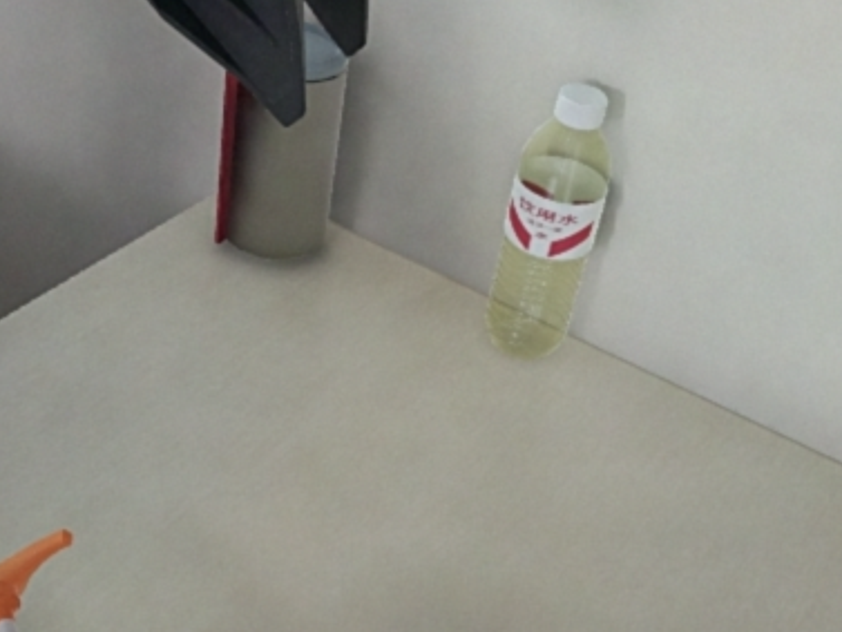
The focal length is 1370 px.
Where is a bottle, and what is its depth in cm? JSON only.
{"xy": [566, 215], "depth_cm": 87.8}
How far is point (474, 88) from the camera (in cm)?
93.3
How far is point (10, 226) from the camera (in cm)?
126.9
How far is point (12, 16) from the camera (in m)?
1.13
